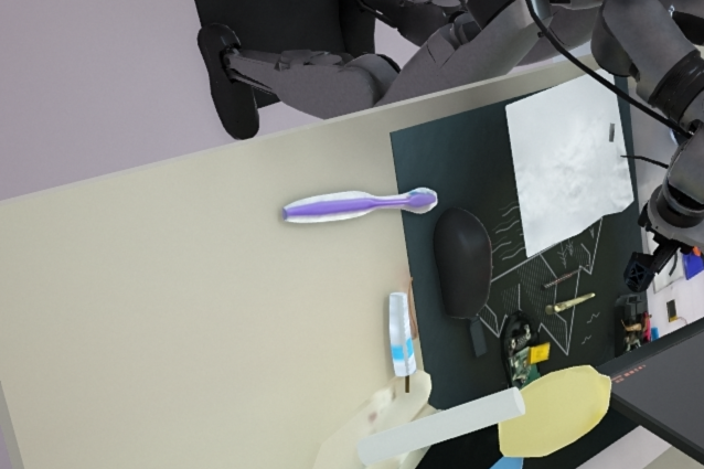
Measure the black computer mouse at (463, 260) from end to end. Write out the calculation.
Real size ≈ 11.9 cm
Opposite edges: (463, 209), (463, 318)
Size in pixels = 318 - 209 = 109 px
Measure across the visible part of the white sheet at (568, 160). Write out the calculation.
Real size ≈ 18.5 cm
Opposite edges: (556, 86), (581, 231)
Size in pixels = √((581 - 556)² + (231 - 86)²) = 147 px
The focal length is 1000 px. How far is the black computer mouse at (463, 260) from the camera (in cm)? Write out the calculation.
Depth = focal length × real size / size in pixels = 1000 × 11.9 / 109 = 109.2 cm
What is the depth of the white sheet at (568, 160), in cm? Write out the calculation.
Depth = focal length × real size / size in pixels = 1000 × 18.5 / 147 = 125.9 cm
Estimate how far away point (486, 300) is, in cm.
111.2
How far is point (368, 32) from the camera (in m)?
1.90
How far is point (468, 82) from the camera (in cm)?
132.9
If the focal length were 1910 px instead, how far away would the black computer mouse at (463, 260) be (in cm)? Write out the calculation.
Depth = focal length × real size / size in pixels = 1910 × 11.9 / 109 = 208.5 cm
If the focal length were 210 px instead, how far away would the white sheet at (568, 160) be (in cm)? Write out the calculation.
Depth = focal length × real size / size in pixels = 210 × 18.5 / 147 = 26.4 cm
